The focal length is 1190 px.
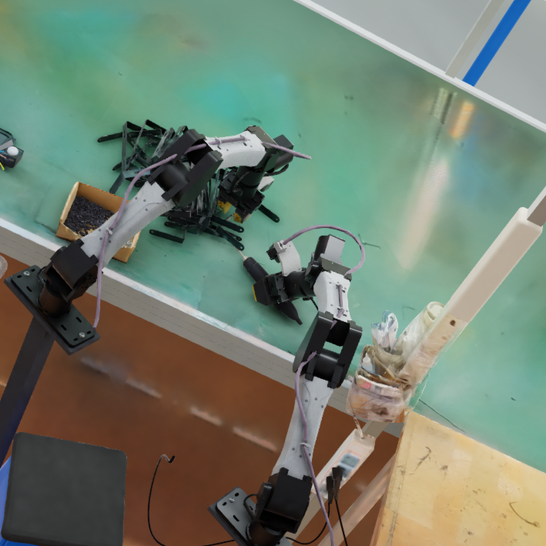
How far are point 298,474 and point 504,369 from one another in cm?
81.5

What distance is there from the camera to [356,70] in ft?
11.01

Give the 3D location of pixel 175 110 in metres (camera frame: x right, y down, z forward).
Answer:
(-0.241, -0.401, 2.942)

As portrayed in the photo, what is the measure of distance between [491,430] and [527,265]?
59.6 centimetres

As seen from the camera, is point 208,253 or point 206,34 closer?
point 208,253

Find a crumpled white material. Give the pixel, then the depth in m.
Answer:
(386, 336), 2.444 m

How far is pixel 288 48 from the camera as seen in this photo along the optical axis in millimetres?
3297

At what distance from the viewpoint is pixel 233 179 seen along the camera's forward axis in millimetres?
2613

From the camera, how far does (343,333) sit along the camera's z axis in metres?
2.26

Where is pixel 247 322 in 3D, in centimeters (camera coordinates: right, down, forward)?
(-5.5, 10.6, 257.5)

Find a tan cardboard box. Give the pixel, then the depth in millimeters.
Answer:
(103, 199), 2605 millimeters

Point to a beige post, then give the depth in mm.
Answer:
(413, 366), 2411 mm

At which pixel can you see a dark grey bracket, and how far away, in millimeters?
(225, 224), 2679 millimeters

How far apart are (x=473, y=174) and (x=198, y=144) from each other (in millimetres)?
1139

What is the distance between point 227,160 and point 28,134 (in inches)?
22.07

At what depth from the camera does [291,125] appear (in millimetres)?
3079

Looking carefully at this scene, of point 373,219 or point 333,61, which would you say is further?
point 333,61

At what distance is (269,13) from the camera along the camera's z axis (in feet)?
11.07

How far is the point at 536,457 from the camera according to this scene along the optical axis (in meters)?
2.64

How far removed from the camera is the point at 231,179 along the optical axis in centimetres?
265.6

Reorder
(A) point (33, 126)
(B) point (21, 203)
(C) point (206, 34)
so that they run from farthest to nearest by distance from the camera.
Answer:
(C) point (206, 34) > (A) point (33, 126) > (B) point (21, 203)
